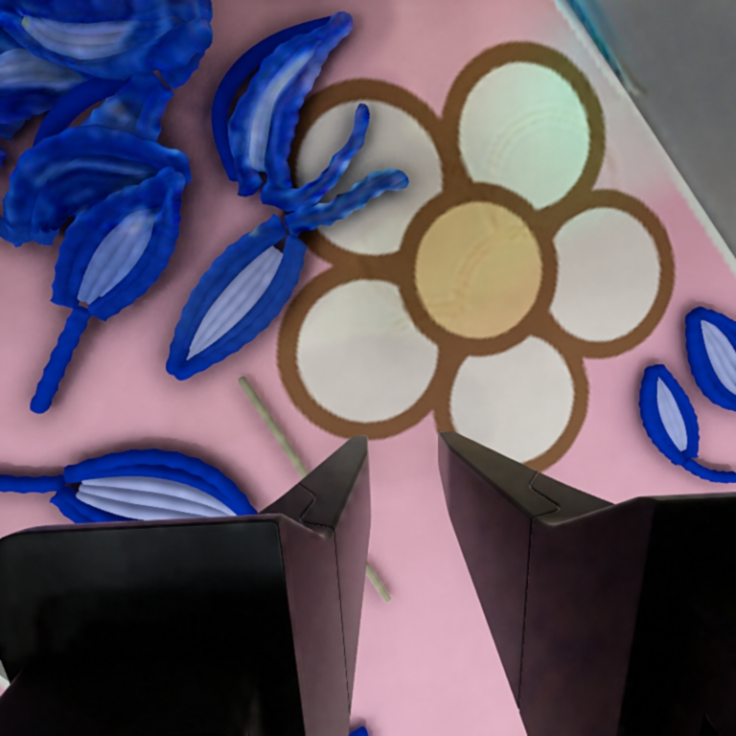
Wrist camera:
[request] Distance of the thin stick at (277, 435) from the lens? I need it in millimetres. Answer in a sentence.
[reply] That's 165 millimeters.
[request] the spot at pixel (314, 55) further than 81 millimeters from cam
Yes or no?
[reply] Yes
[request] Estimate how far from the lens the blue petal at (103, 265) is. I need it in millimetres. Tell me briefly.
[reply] Close to 140 millimeters.
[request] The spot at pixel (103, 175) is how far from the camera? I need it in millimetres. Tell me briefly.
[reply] About 134 millimeters.
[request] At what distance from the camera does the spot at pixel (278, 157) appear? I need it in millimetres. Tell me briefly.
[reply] 151 millimeters from the camera.
